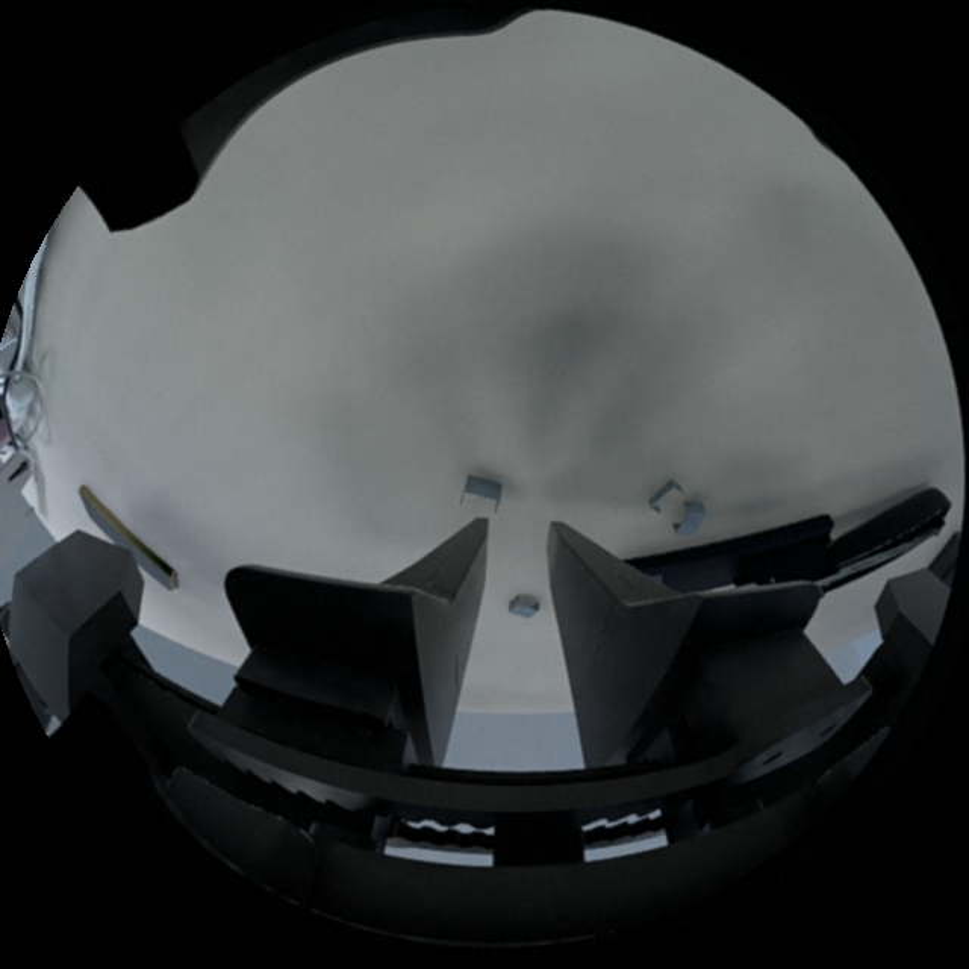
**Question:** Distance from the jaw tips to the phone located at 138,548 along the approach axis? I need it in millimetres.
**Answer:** Close to 74 mm.

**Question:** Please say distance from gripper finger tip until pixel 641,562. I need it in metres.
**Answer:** About 0.064 m straight-line.

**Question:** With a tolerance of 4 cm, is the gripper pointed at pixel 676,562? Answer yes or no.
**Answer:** No.

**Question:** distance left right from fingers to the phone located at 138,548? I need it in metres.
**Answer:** Maybe 0.370 m left.

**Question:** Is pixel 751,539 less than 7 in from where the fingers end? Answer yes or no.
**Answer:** Yes.

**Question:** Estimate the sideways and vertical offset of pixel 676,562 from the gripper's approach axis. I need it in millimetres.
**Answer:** Shift 70 mm right and 22 mm down.

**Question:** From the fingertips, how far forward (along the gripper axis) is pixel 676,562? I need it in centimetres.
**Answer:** Roughly 1.5 cm.

